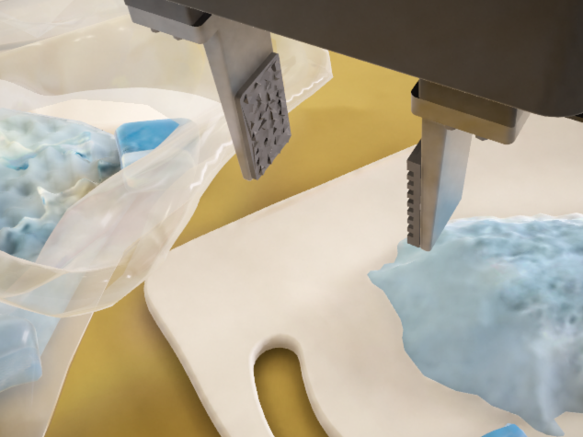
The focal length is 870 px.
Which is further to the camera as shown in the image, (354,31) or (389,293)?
(389,293)

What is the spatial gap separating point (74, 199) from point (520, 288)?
18.3 centimetres

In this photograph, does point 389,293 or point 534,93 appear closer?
point 534,93

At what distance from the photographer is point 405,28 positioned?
0.19m

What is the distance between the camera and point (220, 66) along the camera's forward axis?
0.815ft

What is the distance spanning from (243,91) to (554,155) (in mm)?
168

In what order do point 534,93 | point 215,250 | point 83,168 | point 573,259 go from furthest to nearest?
point 83,168 > point 215,250 > point 573,259 > point 534,93

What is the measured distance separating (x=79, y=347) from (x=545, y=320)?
16.2 centimetres

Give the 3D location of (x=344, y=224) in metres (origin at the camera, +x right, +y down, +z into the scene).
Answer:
(0.021, 0.002, 0.344)

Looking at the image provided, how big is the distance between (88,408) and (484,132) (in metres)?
0.17

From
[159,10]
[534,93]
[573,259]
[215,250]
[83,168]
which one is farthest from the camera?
[83,168]

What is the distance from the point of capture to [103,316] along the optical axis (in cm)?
32.3

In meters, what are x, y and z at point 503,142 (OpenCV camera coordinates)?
(0.049, -0.017, 0.200)

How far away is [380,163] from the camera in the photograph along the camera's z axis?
1.217ft

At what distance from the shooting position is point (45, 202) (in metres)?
0.36

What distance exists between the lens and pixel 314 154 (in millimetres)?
389

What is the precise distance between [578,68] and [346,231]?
0.18 m

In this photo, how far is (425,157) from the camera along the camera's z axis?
23.0 cm

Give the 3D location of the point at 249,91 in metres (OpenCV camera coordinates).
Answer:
(-0.013, -0.038, 0.260)

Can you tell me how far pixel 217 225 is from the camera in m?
0.36

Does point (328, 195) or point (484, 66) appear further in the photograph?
point (328, 195)

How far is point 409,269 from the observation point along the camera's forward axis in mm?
314

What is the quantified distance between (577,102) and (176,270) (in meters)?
0.19
